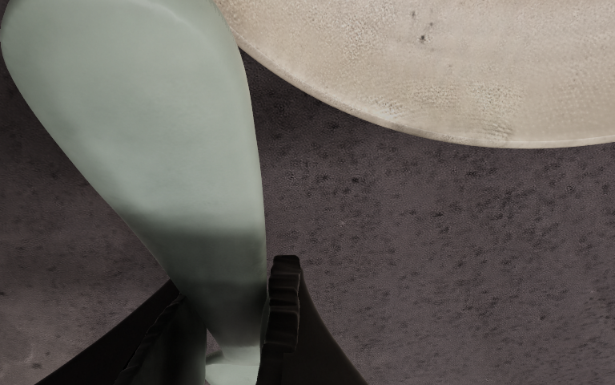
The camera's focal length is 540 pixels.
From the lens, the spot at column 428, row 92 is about 14cm away.
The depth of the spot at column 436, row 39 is 14cm.
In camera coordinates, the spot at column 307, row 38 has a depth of 13cm.
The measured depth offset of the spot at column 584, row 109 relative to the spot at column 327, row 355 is 7cm.
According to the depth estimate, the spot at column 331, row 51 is 13cm from the camera.
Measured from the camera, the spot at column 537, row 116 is 14cm away.
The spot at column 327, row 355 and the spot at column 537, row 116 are 10cm apart.
